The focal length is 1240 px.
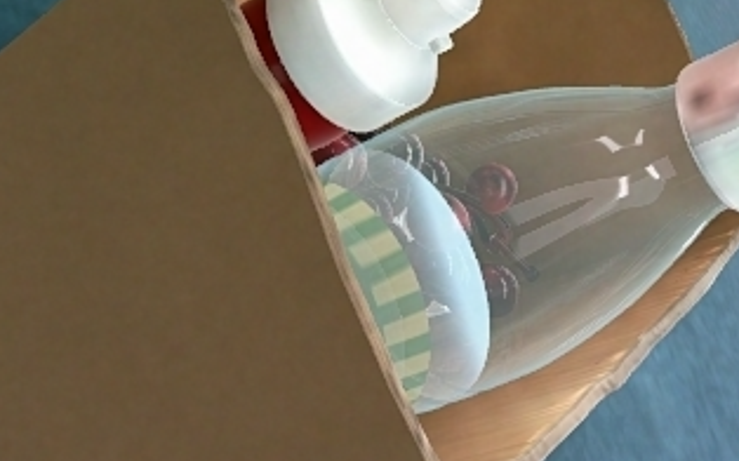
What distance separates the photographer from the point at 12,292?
0.288 m

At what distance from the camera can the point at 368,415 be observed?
0.235m

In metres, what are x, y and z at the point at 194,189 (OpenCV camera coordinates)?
(-0.035, -0.008, 0.248)

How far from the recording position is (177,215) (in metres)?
0.253

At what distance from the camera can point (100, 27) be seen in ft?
0.839

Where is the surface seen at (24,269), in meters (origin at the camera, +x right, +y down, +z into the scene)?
(-0.080, 0.009, 0.284)

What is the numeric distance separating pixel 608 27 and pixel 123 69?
0.230 meters

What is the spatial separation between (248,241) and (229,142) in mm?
20

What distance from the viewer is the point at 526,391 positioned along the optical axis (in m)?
0.323

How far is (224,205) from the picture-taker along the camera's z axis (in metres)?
0.244

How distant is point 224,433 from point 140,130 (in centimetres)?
6.6

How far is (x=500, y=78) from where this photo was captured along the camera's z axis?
0.460 m

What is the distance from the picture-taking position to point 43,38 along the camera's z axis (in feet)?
0.874

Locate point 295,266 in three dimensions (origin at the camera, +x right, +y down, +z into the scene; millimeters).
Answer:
(-14, 7, 236)

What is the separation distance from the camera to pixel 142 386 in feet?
0.891
